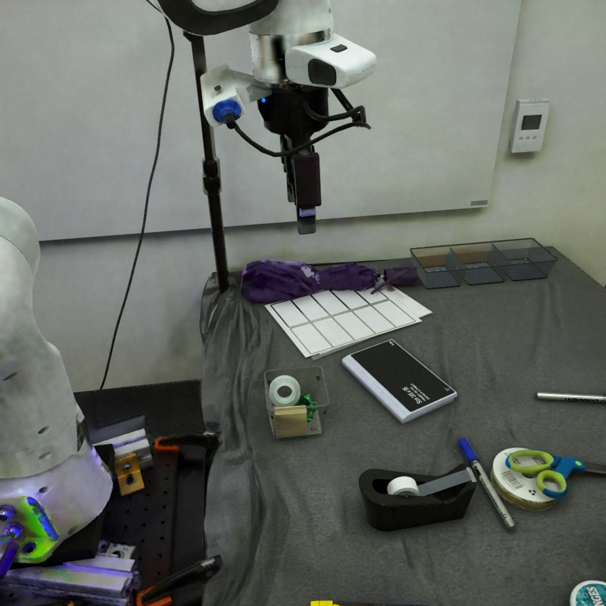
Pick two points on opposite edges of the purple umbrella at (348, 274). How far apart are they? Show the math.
Physical size: about 41.3 cm
Edge pixels: (240, 283), (416, 269)
Apparent size = sqrt((416 - 240)^2 + (283 - 269)^2) = 177 px
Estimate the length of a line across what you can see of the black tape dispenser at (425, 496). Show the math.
Physical size: about 15.1 cm
Edge pixels: (362, 501), (473, 494)
Apparent size = sqrt((473 - 362)^2 + (501 - 494)^2) = 111 px
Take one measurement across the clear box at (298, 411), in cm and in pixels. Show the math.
Physical size: about 11.6 cm
Edge pixels: (294, 368), (301, 437)
Apparent size = sqrt((301 - 294)^2 + (437 - 368)^2) = 69 px
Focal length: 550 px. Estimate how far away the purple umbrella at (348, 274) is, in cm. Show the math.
Depth = focal length * physical size / apparent size = 550 * 41.3 / 177 = 128.3 cm
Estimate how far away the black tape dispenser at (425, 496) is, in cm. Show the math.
Depth = focal length * physical size / apparent size = 550 * 15.1 / 111 = 74.8 cm
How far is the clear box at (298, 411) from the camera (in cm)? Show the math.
Depth = focal length * physical size / apparent size = 550 * 11.6 / 69 = 92.5 cm
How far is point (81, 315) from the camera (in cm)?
141.4
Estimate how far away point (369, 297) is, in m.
1.28
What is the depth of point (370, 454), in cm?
88.1
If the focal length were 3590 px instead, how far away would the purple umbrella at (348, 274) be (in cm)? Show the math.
Depth = focal length * physical size / apparent size = 3590 * 41.3 / 177 = 837.7 cm
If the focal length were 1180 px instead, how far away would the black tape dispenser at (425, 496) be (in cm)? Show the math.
Depth = focal length * physical size / apparent size = 1180 * 15.1 / 111 = 160.5 cm
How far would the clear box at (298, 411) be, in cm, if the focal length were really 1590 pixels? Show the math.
Depth = focal length * physical size / apparent size = 1590 * 11.6 / 69 = 267.3 cm
